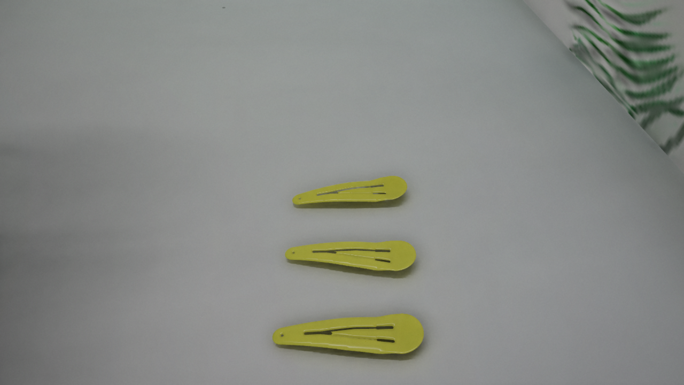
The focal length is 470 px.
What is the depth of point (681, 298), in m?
0.157
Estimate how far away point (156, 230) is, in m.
0.174
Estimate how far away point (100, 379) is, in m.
0.134
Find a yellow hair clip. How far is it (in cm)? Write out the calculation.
Pixel: (403, 334)
Endpoints: (273, 333), (423, 333)
Size in the image = 423 − 273 = 150 px
Actual size ≈ 4.5 cm
Distance from the camera = focal length × actual size ÷ size in the image = 470 × 4.5 ÷ 150 = 14.1 cm
